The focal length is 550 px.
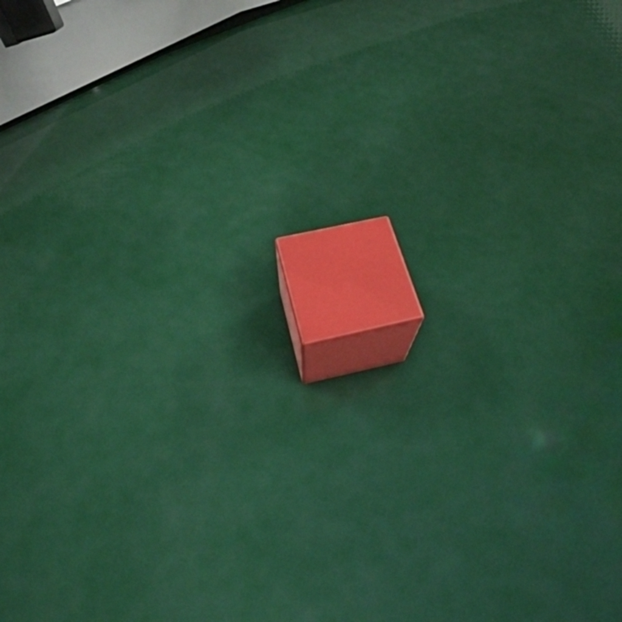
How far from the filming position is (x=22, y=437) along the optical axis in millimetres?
174

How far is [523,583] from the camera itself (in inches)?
6.20

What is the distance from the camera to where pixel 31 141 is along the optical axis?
0.23 m

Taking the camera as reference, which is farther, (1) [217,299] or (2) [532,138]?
(2) [532,138]

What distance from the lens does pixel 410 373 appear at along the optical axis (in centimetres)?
18.4

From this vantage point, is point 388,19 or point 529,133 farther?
point 388,19

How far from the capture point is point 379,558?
0.16 metres

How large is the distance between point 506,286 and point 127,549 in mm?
151

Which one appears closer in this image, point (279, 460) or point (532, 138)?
point (279, 460)

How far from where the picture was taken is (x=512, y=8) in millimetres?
261

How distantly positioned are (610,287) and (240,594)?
160 millimetres

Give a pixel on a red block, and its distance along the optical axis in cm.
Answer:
[378, 311], 15.4 cm

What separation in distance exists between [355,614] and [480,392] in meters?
0.08

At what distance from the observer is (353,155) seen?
22.3 centimetres

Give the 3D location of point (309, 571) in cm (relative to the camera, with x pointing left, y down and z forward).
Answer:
(0.0, 7.5, 15.8)

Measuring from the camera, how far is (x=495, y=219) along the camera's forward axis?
21.0 cm

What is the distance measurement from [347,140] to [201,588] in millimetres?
170

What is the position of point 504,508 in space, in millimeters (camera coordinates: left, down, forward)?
(-58, 59, 166)
